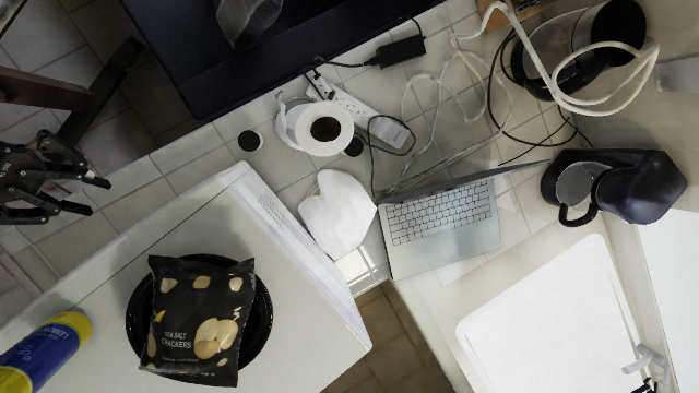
Give me the direct distance from the black power adapter at 387,60 to the laptop at 431,222. 415 mm.
Depth of the white cloth at 347,212 minus depth of the snack bag at 202,329? 364 mm.
Estimate depth: the black power adapter at 387,60. 720 mm.
Estimate how far from the lens the glass coffee pot at 582,193 is. 773 mm.
please estimate depth for the paper towel roll at 296,121 460 mm.
If I'm looking through this camera, how far away is the coffee maker at 632,193? 665 mm.
